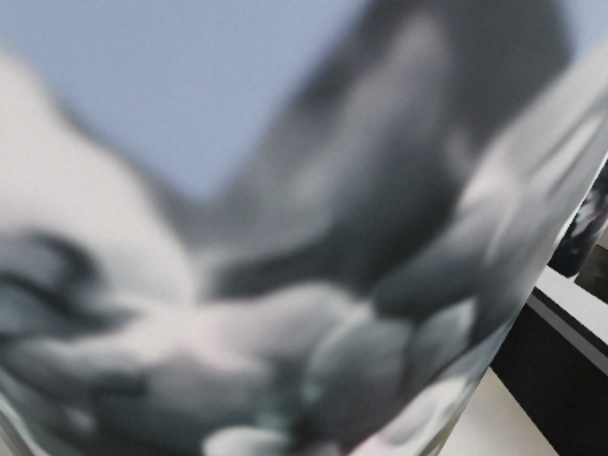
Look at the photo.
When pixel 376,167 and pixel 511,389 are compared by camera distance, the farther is pixel 511,389.
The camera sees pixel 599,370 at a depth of 0.048 m.
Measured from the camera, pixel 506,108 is 0.025 m away.
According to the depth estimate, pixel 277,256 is 0.026 m from the camera.
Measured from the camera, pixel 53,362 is 0.032 m away.
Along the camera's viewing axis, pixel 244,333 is 0.029 m out.
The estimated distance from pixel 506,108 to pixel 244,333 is 0.018 m.
